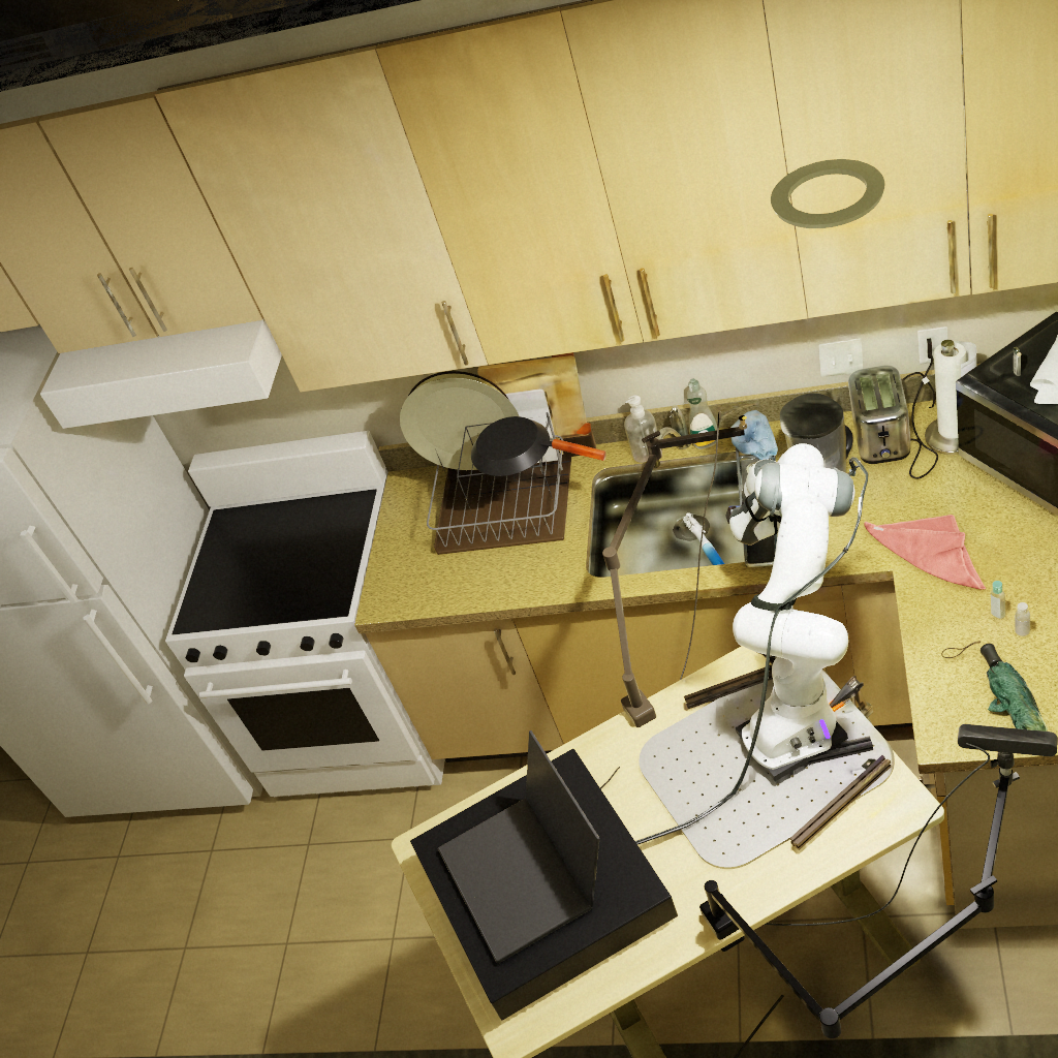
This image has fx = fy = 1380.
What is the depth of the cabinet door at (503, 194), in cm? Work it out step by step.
Physical span ≈ 41.6 cm
Edges: (434, 212), (601, 170)
Span in pixels = √((601 − 434)² + (212 − 170)²) = 172 px
Depth = focal length × physical span ÷ span in pixels = 1380 × 41.6 ÷ 172 = 333.8 cm
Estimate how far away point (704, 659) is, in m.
3.970
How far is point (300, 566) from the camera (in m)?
4.175
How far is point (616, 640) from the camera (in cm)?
393.9
